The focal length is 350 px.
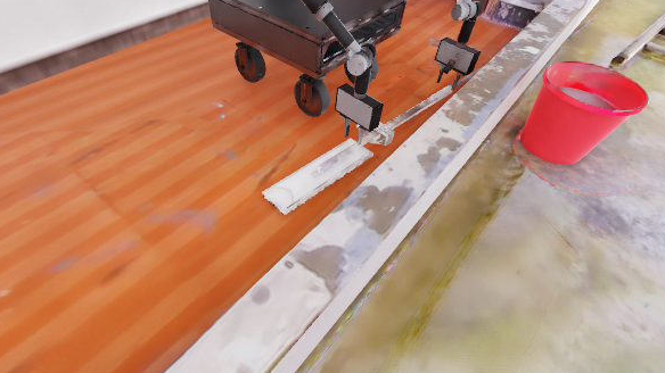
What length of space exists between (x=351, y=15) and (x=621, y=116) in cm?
89.4

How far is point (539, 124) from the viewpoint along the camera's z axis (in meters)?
1.305

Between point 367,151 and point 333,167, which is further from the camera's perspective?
point 367,151

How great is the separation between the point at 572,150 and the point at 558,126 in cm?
11.2

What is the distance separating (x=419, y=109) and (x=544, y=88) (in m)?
0.419

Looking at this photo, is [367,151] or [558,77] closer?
[367,151]

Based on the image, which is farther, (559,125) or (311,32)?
(559,125)

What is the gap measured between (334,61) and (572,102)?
75.6cm

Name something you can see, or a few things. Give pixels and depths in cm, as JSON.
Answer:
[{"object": "red bucket", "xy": [556, 117], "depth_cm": 123.8}]

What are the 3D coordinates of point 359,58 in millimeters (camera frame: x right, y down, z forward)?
(64, -331, 927)

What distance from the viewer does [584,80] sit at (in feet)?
4.470

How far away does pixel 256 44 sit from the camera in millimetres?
1249

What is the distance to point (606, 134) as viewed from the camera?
1.239 m

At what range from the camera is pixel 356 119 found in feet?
3.678

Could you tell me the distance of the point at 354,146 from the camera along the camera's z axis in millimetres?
1247

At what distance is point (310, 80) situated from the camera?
4.146ft

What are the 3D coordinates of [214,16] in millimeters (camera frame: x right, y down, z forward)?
(-446, -637, 1309)

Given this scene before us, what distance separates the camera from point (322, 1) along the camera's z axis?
0.900m
